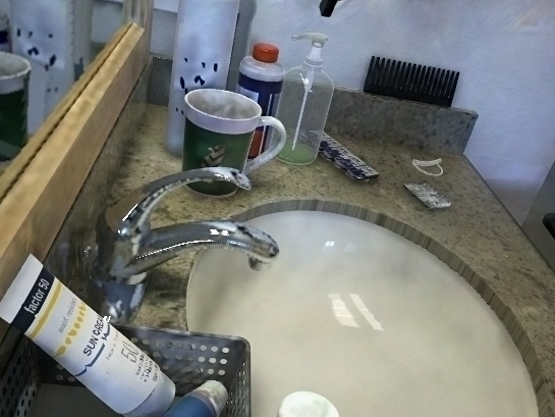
Depth reading at the faucet at pixel (120, 295)? Round it.
48cm
When you look at this photo, can you tell me which of the two, the white tube at pixel (45, 313) or the spot at pixel (479, 289), is positioned farther away from the camera that took it?
The spot at pixel (479, 289)
How far does the mug at pixel (220, 128) sit from the black comb at pixel (420, 96)? Round it.
43cm
The faucet at pixel (120, 295) from the white tube at pixel (45, 313), distance? Round it.
14cm
